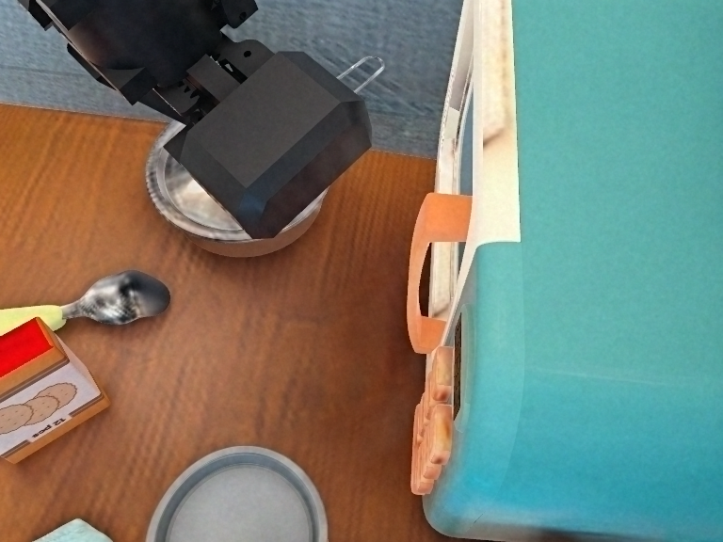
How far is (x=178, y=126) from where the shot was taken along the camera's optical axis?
36.4 cm

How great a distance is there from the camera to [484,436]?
0.18 metres

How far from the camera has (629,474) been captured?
0.18 metres

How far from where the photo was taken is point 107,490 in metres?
0.30

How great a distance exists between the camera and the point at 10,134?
39.9cm

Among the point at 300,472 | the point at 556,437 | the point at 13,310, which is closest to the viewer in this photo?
the point at 556,437

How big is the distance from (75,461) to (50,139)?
0.20 meters

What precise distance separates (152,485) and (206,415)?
3.9 centimetres

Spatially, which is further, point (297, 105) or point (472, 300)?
point (297, 105)

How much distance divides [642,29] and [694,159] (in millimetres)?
60

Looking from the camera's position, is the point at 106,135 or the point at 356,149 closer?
the point at 356,149

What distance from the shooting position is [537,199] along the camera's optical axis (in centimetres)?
19.5

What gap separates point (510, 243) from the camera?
18.7cm

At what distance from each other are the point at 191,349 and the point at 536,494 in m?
0.20

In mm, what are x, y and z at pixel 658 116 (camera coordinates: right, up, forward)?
(97, 50, 213)

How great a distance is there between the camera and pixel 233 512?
0.25 meters

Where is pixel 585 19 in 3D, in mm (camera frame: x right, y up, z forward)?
(81, 91, 237)
